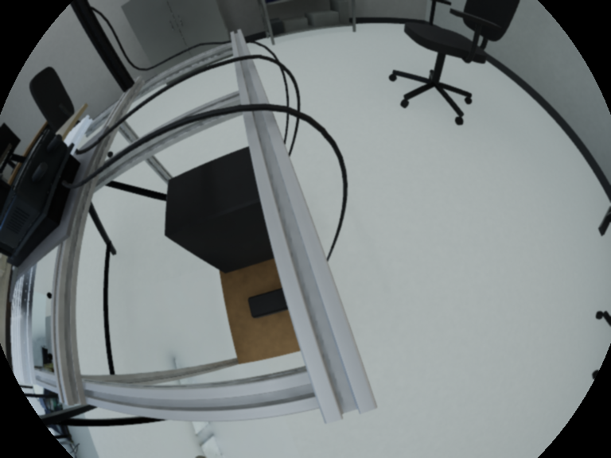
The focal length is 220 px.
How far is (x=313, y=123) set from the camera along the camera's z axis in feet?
0.427

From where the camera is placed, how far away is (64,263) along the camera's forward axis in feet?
0.366

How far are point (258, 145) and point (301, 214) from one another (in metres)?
0.053

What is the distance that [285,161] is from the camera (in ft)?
0.365

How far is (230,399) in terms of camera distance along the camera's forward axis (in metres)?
0.087

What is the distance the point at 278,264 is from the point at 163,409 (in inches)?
4.41

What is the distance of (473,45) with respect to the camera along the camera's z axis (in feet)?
1.942

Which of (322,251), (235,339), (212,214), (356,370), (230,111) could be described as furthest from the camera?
(235,339)

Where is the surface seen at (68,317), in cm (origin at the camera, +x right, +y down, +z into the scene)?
(-19.8, 7.4, 10.1)

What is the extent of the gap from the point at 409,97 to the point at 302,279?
1.421 metres

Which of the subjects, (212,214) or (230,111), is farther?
(212,214)

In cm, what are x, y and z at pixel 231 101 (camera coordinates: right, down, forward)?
(-7.0, -12.2, 18.3)

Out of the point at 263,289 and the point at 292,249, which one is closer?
the point at 292,249

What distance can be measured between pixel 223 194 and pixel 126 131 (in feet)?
0.916

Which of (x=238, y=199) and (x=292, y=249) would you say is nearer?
(x=292, y=249)

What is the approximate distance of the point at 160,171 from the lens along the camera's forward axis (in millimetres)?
481

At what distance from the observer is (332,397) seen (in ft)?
0.209

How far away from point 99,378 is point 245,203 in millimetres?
371

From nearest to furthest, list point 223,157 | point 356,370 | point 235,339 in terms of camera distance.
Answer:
point 356,370 < point 223,157 < point 235,339

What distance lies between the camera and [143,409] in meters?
0.078

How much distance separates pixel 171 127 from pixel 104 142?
0.682ft

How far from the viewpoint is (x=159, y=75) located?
0.288 m

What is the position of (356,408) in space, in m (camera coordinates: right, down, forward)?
(0.019, 0.068, 0.065)
